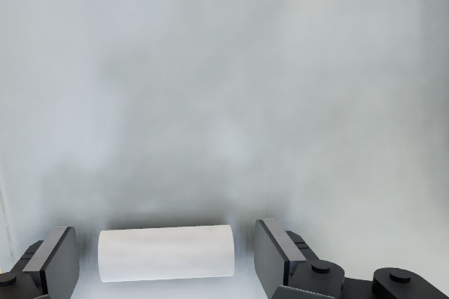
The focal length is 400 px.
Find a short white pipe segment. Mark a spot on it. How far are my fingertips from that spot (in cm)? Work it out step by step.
Where the fingertips would meet: pixel (166, 245), depth ≈ 15.2 cm
Short white pipe segment: pixel (218, 253), depth ≈ 13.9 cm
Ahead = object depth - fingertip depth = 13.9 - 15.2 = -1.3 cm
Right of the fingertips ≈ 1.9 cm
Down from the fingertips ≈ 0.1 cm
Straight-line distance = sqrt(ahead^2 + right^2 + down^2) = sqrt((-1.3)^2 + 1.9^2 + 0.1^2) = 2.3 cm
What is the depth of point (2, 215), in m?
0.15
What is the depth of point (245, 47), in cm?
13.6
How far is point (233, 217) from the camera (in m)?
0.15
